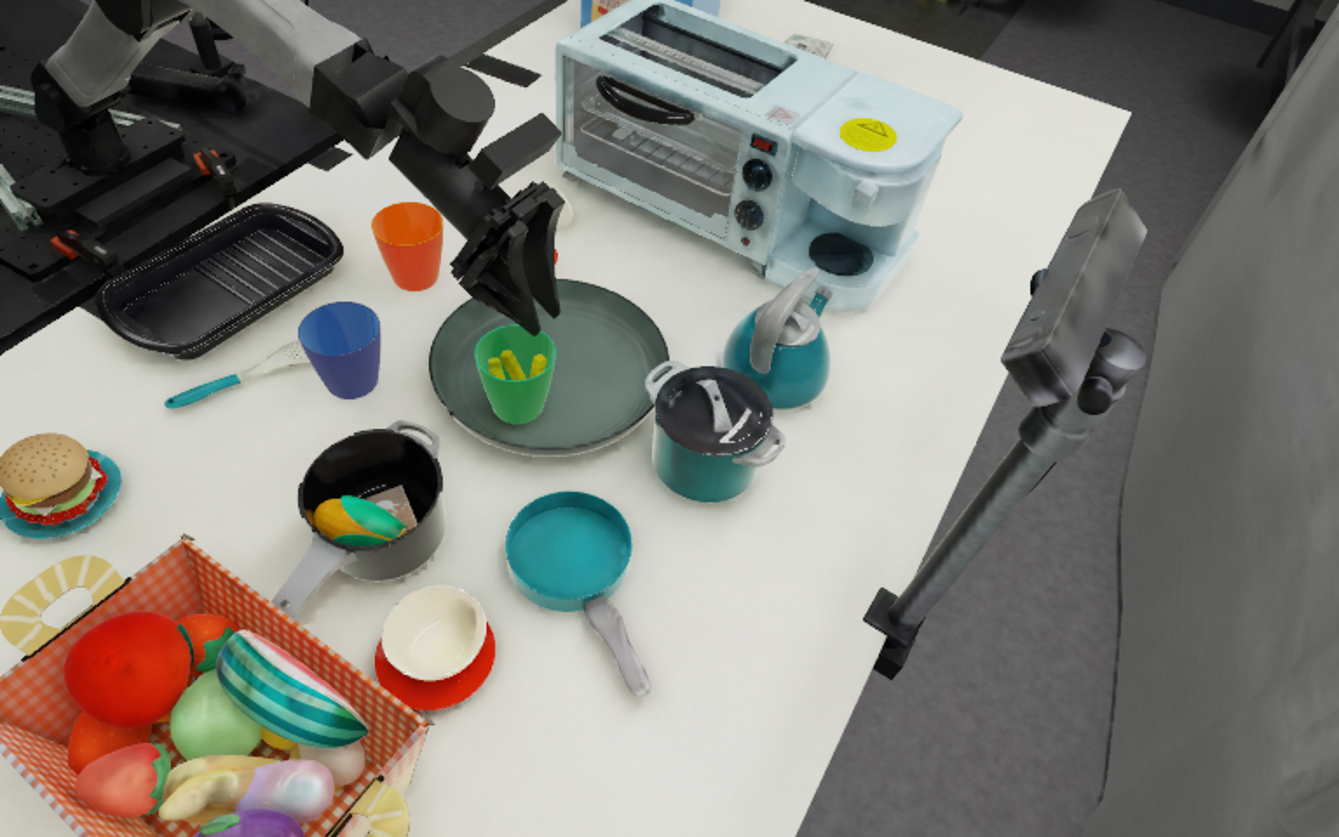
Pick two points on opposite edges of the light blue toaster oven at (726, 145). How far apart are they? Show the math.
Physical size ≈ 46.1 cm
Edges: (556, 82), (918, 217)
Apparent size = √((918 - 556)² + (217 - 82)²) = 386 px
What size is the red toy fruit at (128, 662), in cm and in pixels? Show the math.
Physical size ≈ 7.9 cm
Edges: (93, 627), (173, 707)
Apparent size = √((173 - 93)² + (707 - 627)²) = 113 px
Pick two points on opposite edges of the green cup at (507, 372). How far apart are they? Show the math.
Physical size ≈ 7.8 cm
Edges: (477, 364), (550, 383)
Apparent size = √((550 - 477)² + (383 - 364)²) = 75 px
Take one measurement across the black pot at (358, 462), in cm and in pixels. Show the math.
Physical size ≈ 12.3 cm
Edges: (327, 448), (379, 580)
Apparent size = √((379 - 327)² + (580 - 448)²) = 142 px
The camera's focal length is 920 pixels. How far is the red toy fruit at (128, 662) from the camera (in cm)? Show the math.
Distance = focal length × physical size / apparent size = 920 × 7.9 / 113 = 64.3 cm
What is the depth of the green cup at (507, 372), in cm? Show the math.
Distance = focal length × physical size / apparent size = 920 × 7.8 / 75 = 95.7 cm
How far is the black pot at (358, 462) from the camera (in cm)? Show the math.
Distance = focal length × physical size / apparent size = 920 × 12.3 / 142 = 79.7 cm
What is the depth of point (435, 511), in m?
0.775
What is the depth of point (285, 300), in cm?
102.2
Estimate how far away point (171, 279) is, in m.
1.034
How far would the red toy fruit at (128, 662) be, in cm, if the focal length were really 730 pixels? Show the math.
Distance = focal length × physical size / apparent size = 730 × 7.9 / 113 = 51.0 cm
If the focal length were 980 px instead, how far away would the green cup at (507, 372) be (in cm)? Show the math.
Distance = focal length × physical size / apparent size = 980 × 7.8 / 75 = 101.9 cm
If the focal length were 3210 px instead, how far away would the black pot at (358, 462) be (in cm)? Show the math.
Distance = focal length × physical size / apparent size = 3210 × 12.3 / 142 = 278.0 cm
